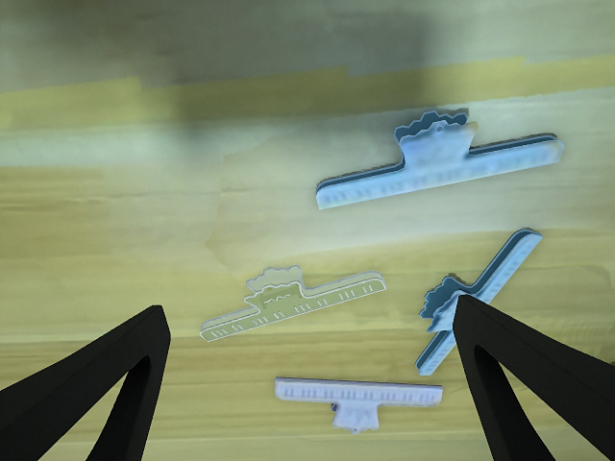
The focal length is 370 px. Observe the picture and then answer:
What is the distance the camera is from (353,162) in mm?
224

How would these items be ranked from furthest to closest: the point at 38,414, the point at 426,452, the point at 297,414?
1. the point at 426,452
2. the point at 297,414
3. the point at 38,414

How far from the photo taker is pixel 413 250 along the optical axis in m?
0.255

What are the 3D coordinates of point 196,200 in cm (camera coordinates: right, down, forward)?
(-7.1, -1.9, 23.7)

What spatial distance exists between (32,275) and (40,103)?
0.422 feet

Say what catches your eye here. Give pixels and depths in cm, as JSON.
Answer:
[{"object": "blue bag clip", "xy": [490, 283], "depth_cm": 25.8}, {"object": "lilac bag clip", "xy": [348, 400], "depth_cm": 32.0}, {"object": "clear yellow bag clip", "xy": [271, 289], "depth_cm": 24.8}]

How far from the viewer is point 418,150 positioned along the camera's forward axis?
0.205 metres

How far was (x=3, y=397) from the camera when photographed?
0.214 ft

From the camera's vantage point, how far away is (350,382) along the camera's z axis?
31.9 cm

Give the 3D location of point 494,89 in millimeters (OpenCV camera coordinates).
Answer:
(103, -78, 204)

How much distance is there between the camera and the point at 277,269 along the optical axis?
0.261 meters

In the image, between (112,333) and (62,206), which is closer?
(112,333)

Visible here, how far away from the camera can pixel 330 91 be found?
20.4 centimetres

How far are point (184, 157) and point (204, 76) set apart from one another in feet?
0.162

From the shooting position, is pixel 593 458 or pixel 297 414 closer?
pixel 297 414

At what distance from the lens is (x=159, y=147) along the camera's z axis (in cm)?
22.0

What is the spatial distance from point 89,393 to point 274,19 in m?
0.181

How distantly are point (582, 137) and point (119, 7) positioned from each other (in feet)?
0.865
